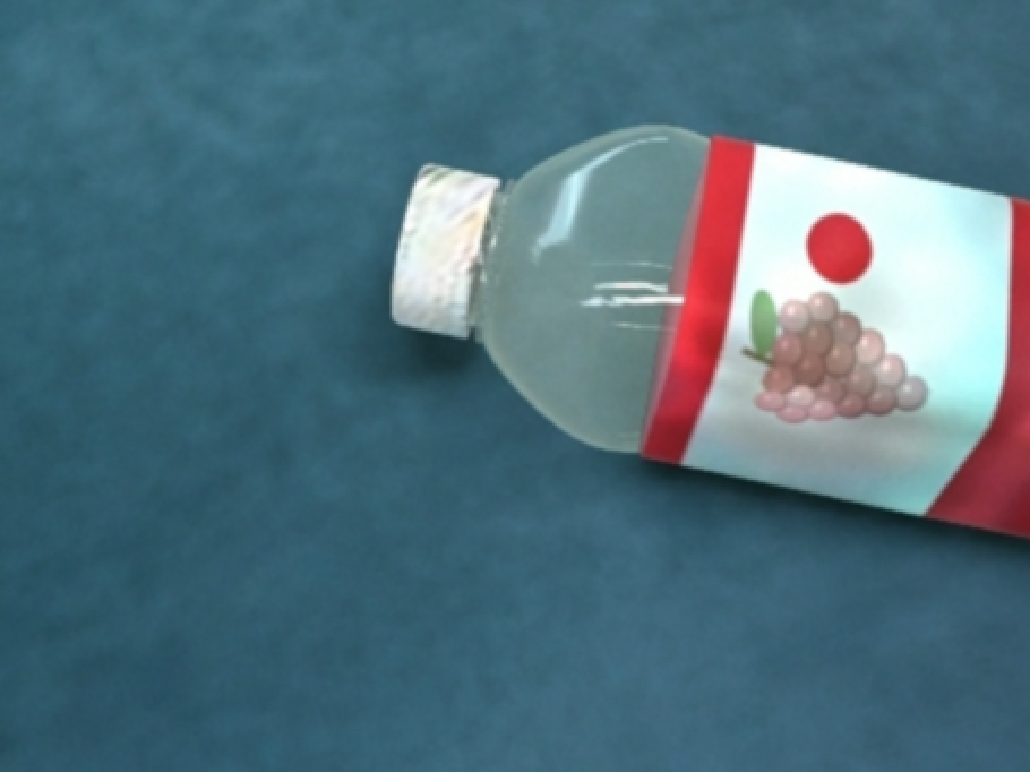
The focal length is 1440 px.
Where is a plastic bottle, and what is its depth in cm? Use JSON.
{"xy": [730, 329], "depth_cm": 29.1}
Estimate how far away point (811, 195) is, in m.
0.307
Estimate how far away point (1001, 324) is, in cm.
29.4
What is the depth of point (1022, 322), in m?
0.294
